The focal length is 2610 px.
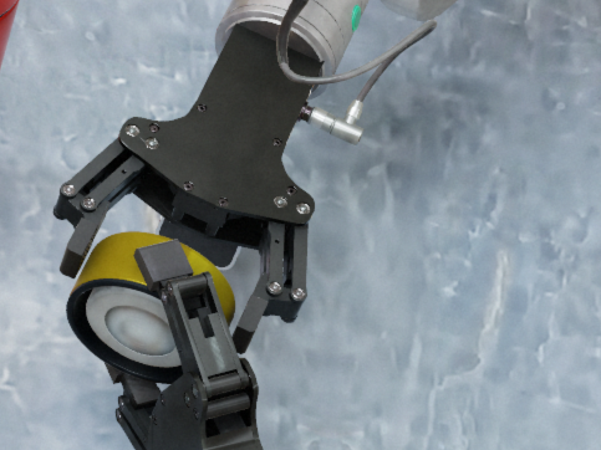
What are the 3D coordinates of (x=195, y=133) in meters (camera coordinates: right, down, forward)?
(-0.045, -0.039, 1.123)

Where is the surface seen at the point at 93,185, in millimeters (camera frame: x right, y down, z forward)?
(-88, -17, 1112)

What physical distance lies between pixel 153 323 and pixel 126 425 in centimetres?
6.1

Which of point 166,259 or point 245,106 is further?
point 245,106

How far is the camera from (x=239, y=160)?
112.1 centimetres

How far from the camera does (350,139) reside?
1.159m

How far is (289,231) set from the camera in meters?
1.123

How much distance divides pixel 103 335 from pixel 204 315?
67 mm

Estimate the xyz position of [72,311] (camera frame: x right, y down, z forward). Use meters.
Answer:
(-0.095, 0.036, 1.085)

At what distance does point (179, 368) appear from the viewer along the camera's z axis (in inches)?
43.35

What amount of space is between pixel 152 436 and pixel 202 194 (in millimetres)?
106

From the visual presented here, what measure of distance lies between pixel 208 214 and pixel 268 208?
26mm

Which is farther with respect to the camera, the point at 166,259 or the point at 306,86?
the point at 306,86

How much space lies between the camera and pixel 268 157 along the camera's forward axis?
1126 mm

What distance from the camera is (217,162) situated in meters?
1.117

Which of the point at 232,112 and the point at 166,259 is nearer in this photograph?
the point at 166,259

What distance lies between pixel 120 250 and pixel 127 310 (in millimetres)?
25

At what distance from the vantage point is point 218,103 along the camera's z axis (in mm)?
1136

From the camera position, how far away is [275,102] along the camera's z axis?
1144mm

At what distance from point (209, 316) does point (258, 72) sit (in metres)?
0.157

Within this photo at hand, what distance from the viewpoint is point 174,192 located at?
1117 mm
